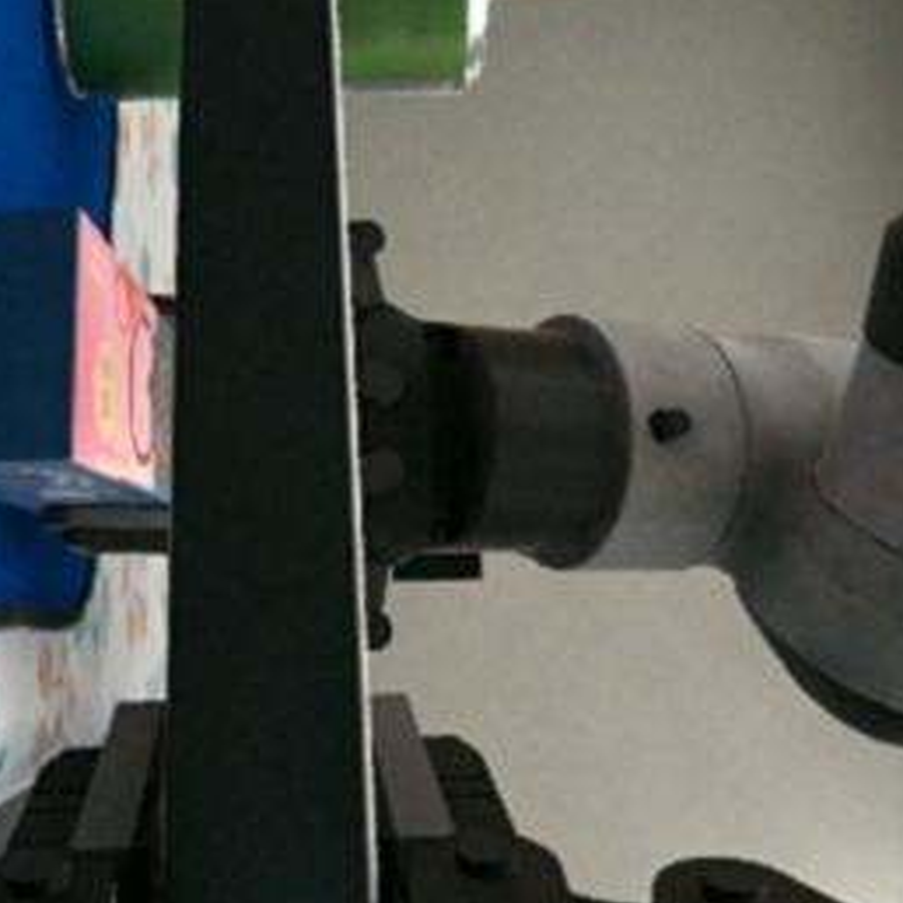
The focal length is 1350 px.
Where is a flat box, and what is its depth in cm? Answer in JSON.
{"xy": [295, 565], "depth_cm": 11.8}
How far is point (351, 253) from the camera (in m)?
0.430
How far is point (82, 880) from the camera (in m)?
0.105
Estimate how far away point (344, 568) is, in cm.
11.8
